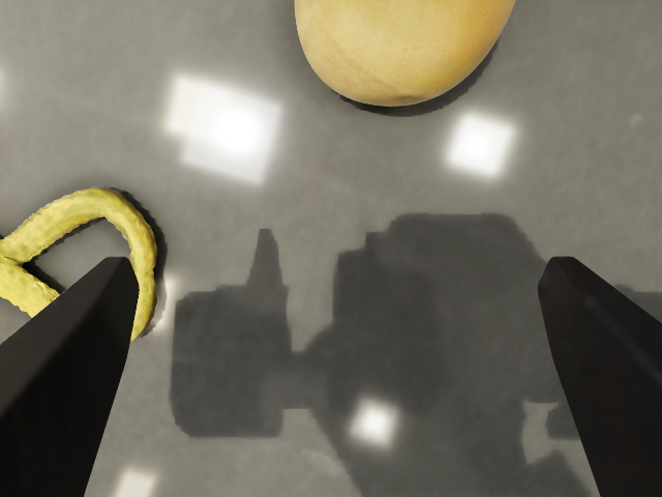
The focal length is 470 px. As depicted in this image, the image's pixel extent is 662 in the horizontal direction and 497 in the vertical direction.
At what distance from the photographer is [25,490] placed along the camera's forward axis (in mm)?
68

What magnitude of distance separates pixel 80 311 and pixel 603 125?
0.624 feet

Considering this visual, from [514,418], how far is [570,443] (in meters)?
0.028

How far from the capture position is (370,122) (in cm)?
18.2

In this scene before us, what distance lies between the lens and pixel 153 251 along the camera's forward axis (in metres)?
0.181

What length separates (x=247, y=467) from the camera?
209 mm

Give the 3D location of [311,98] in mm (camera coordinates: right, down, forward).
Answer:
(-7, -57, 180)

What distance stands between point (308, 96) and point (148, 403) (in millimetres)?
146

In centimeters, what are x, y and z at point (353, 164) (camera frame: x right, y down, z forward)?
(0.9, -3.3, 18.5)

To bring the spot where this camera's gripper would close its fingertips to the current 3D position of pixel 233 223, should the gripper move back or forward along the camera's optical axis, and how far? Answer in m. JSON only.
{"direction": "forward", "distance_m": 0.089}

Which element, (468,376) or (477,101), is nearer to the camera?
(477,101)

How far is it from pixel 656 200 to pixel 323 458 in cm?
17.5

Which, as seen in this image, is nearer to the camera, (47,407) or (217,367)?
(47,407)

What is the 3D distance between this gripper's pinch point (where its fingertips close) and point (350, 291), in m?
0.096

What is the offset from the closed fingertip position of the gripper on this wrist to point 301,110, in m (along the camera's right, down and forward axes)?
(-0.013, -0.059, 0.081)

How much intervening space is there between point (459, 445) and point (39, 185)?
0.207m

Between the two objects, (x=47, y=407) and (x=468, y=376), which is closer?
(x=47, y=407)

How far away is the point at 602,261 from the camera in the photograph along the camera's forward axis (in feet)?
0.636

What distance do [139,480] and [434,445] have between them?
0.437 ft

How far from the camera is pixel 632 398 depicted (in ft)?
0.245

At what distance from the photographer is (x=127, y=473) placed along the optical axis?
0.209 meters

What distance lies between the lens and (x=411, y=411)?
20.5 centimetres

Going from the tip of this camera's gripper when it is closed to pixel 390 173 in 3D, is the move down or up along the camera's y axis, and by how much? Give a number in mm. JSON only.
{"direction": "up", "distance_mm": 35}

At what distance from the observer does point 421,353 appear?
200 mm

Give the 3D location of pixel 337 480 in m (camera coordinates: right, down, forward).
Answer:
(0.003, 0.104, 0.211)
